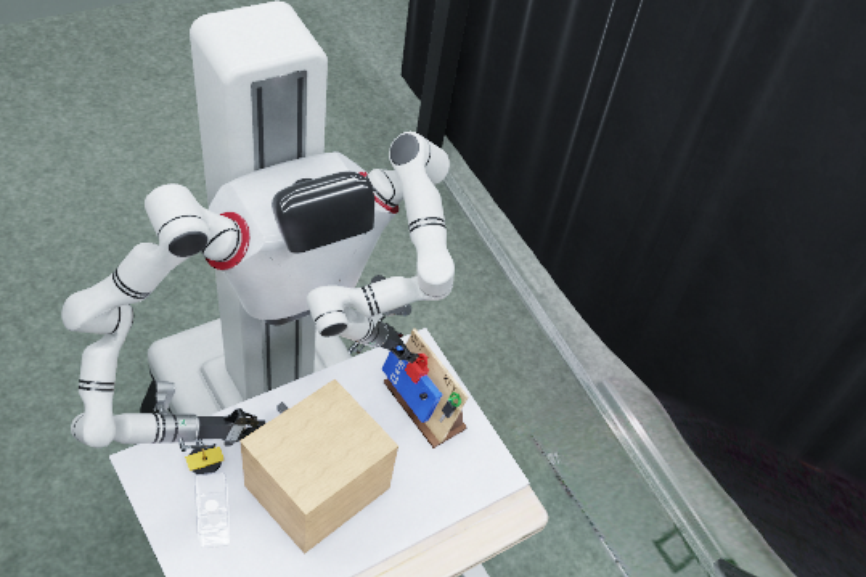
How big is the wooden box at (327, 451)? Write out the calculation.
Real size: about 31.0 cm
Endpoints: (264, 507), (369, 415)
Apparent size = sqrt((369 - 264)^2 + (507 - 415)^2) = 140 px
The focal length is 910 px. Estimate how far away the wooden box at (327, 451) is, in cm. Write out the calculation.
Depth = focal length * real size / apparent size = 910 * 31.0 / 140 = 201.5 cm
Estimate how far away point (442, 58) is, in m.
3.182
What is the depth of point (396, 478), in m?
2.111
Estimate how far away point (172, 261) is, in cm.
157.1
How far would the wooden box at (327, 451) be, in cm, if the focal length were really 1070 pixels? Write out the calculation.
Depth = focal length * real size / apparent size = 1070 * 31.0 / 140 = 236.9 cm
